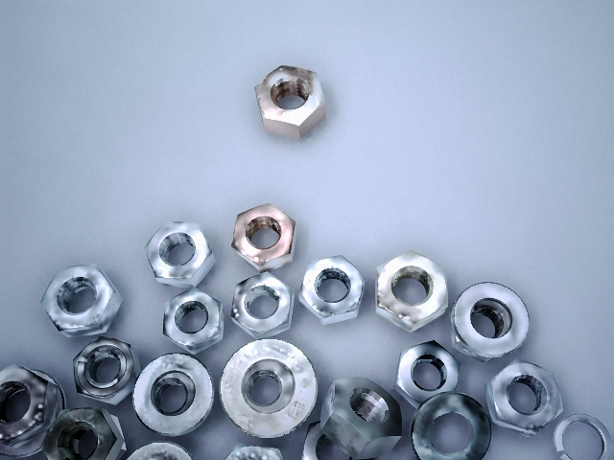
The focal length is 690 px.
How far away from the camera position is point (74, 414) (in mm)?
135

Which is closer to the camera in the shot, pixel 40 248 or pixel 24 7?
pixel 40 248

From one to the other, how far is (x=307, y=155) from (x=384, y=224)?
2.6 centimetres

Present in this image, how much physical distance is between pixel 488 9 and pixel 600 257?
0.242 feet

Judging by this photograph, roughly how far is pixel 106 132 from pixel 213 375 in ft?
0.23

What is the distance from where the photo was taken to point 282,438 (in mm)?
144

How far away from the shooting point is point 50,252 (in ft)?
0.53

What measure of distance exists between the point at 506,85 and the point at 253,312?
0.09m

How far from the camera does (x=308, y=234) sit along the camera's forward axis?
0.16 meters

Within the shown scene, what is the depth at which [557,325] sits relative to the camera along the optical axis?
15.1 cm

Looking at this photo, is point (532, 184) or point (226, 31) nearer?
point (532, 184)

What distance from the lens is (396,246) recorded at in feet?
0.52

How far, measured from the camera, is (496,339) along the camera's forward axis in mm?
142

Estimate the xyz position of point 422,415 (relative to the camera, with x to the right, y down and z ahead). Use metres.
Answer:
(0.023, 0.037, 0.137)

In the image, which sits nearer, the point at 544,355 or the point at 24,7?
the point at 544,355

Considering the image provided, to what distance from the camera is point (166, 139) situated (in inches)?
6.81

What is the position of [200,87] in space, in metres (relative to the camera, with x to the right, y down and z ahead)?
(-0.028, -0.037, 0.179)
